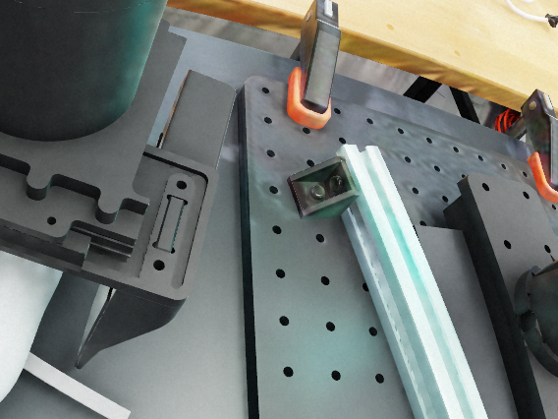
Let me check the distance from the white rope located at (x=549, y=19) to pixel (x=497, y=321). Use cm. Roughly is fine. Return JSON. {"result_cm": 55}
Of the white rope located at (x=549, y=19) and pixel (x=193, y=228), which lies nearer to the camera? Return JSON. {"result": "pixel (x=193, y=228)"}
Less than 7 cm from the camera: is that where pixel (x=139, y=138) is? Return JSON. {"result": false}
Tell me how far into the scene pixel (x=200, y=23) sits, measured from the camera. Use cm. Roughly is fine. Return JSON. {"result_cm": 157}
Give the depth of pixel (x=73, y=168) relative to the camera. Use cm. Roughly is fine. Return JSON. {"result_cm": 15}
